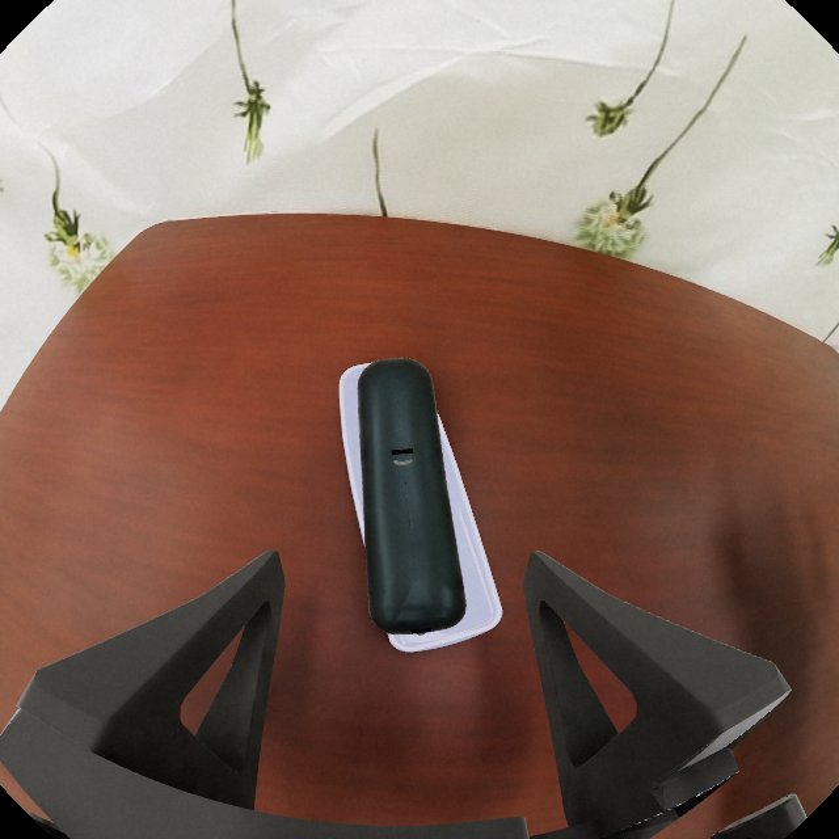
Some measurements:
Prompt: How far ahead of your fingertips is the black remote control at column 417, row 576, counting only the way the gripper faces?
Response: 34 millimetres.

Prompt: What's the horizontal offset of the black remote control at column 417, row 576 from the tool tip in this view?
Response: Right: 5 millimetres.

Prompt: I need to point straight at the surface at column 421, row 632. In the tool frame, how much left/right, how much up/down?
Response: Right: 6 millimetres; down: 56 millimetres.

